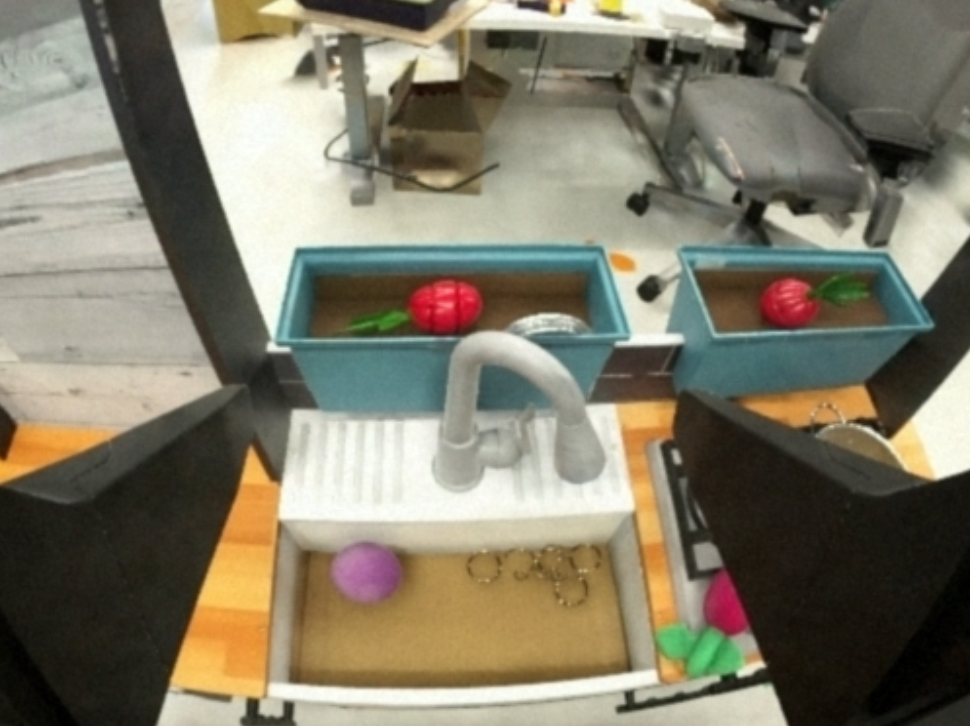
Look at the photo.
Along the gripper's pointing direction, the teal planter box at (699,365) lies ahead of the fingertips by 0.31 meters.
The side offset from the fingertips to the surface at (604,510) works out to 0.14 meters to the right.
Only counting the approach direction, the red toy vegetable at (432,311) is forward of the fingertip plane by 0.32 meters.
Along the tool axis, the purple ball sits beyond the tool tip by 0.28 meters.
Relative to the gripper, the red radish at (797,307) is on the right.
To point straight at the grey faucet at (451,469), the robot's hand shifts in its camera picture down.
The pink radish at (678,641) is positioned to the gripper's right.
